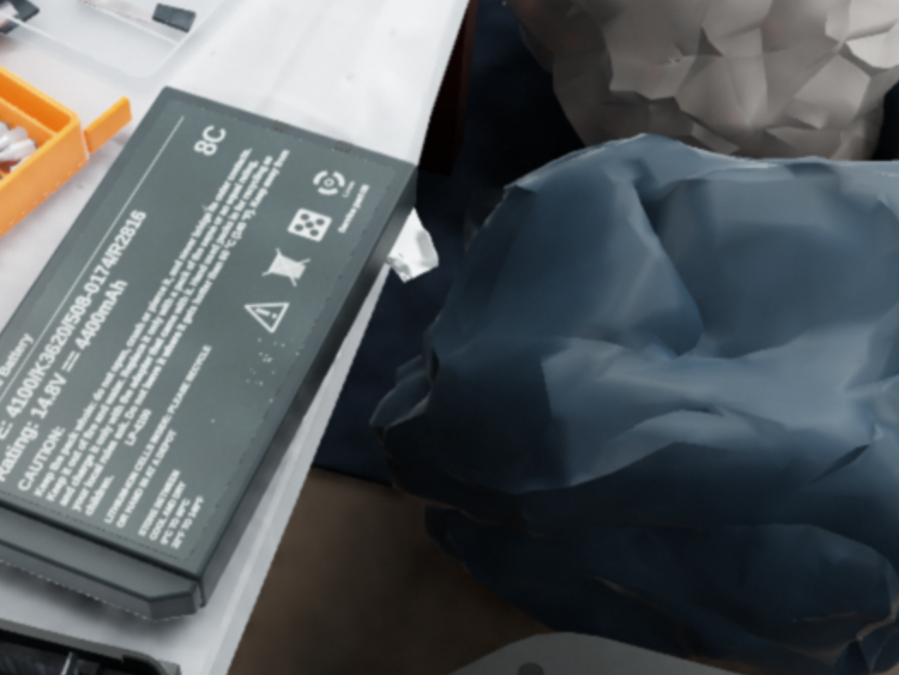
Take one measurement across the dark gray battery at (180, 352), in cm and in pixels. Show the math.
True span ~ 8.0 cm
Endpoints: (36, 277), (304, 417)
Apparent span = sqrt((304 - 36)**2 + (417 - 277)**2) = 302 px
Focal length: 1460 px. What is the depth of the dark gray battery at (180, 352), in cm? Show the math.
Distance = focal length * true span / apparent span = 1460 * 8.0 / 302 = 38.7 cm
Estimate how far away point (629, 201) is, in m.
0.97
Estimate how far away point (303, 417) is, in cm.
37.6
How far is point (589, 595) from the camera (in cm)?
103.9
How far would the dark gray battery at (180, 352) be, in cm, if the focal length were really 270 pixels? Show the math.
Distance = focal length * true span / apparent span = 270 * 8.0 / 302 = 7.2 cm
